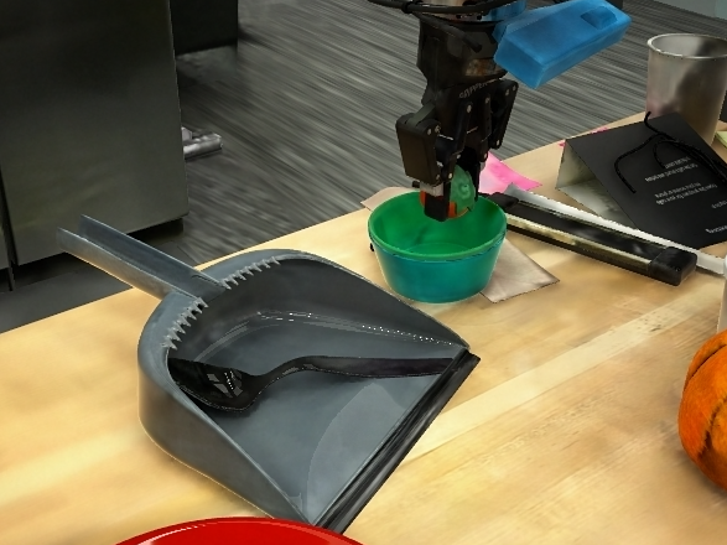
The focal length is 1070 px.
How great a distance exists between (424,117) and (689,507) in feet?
1.117

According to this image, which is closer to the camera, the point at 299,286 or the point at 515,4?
the point at 515,4

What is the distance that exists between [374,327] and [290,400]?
0.118m

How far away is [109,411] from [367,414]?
0.630 feet

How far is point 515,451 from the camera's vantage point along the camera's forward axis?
2.458 ft

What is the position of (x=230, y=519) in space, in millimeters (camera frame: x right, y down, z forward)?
(-81, 150, 653)

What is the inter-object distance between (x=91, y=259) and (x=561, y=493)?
0.391 meters

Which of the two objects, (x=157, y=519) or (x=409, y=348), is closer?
(x=157, y=519)

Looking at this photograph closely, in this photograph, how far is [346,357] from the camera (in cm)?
81.4

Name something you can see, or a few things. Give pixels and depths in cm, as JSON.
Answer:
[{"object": "black utensil", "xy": [201, 385], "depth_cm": 79.2}, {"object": "green bowl", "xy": [439, 260], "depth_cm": 88.0}, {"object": "long black bar", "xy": [674, 260], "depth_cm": 94.1}]

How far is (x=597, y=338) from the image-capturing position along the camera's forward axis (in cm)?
87.0

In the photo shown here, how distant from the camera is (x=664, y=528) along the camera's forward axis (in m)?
0.682

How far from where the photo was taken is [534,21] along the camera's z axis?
2.535 ft

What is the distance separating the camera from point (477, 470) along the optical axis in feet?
2.404

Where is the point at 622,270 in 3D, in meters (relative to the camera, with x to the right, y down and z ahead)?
(0.232, -0.002, 0.964)

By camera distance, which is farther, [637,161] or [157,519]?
[637,161]

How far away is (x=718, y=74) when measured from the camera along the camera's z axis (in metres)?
1.133

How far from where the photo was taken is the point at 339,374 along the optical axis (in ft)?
2.668
